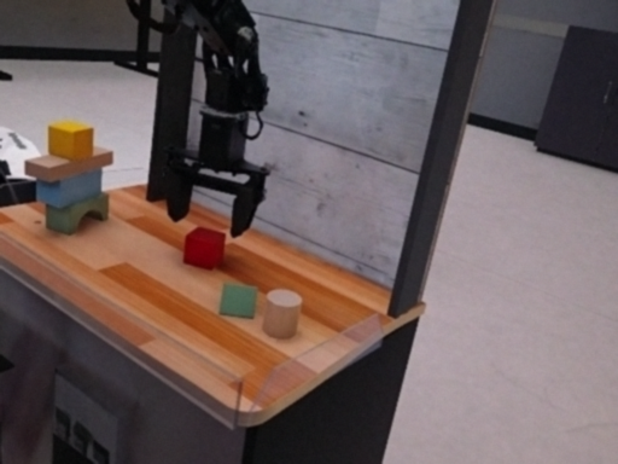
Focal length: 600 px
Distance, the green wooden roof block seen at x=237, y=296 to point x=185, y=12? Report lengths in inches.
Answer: The vector from the green wooden roof block seen at x=237, y=296 to point x=185, y=12 has a length of 9.1 inches.
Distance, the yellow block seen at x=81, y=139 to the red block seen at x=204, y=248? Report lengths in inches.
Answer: The vector from the yellow block seen at x=81, y=139 to the red block seen at x=204, y=248 has a length of 6.2 inches.
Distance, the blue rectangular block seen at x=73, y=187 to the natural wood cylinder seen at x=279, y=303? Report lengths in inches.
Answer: The vector from the blue rectangular block seen at x=73, y=187 to the natural wood cylinder seen at x=279, y=303 has a length of 10.0 inches.
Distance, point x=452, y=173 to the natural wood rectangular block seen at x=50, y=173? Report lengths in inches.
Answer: The vector from point x=452, y=173 to the natural wood rectangular block seen at x=50, y=173 has a length of 14.2 inches.
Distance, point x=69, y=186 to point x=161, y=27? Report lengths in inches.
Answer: The vector from point x=69, y=186 to point x=161, y=27 has a length of 8.4 inches.
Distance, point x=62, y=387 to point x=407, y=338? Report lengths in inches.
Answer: The vector from point x=62, y=387 to point x=407, y=338 has a length of 12.4 inches.
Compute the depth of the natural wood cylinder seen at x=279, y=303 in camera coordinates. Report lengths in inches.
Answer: Measured from the camera, the natural wood cylinder seen at x=279, y=303 is 18.4 inches away.
